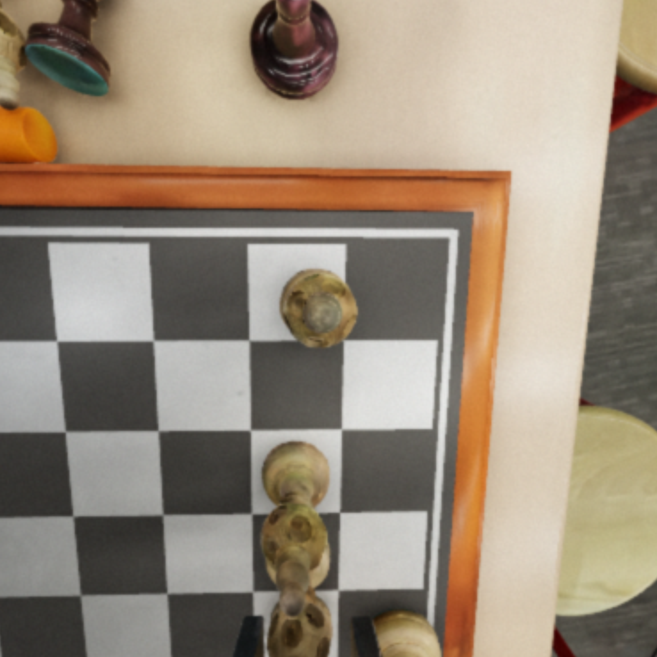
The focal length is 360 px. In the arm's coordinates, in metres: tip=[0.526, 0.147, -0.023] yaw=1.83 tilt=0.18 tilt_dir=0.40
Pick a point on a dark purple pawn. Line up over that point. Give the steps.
Dark purple pawn: at (307, 36)
Going straight down, the gripper lands at: (306, 627)
Offset right in the image ≈ 0.002 m
Offset up in the image ≈ 0.211 m
Image right, in the arm's axes = (cos(yaw), sin(yaw)) = (cos(1.83), sin(1.83)) = (-0.256, 0.967)
Image up, in the arm's axes = (-sin(yaw), cos(yaw)) = (-0.967, -0.256)
Move = offset right * image right + offset up * image up = 0.002 * (-0.256, 0.967) + 0.211 * (-0.967, -0.256) = (-0.205, -0.052) m
New position = tip + move = (0.526, 0.147) + (-0.205, -0.052) = (0.321, 0.095) m
Distance to move = sqrt((-0.205)^2 + (-0.052)^2) = 0.211 m
Lined up before moving (within 0.02 m)? 0.211 >= 0.02, so no
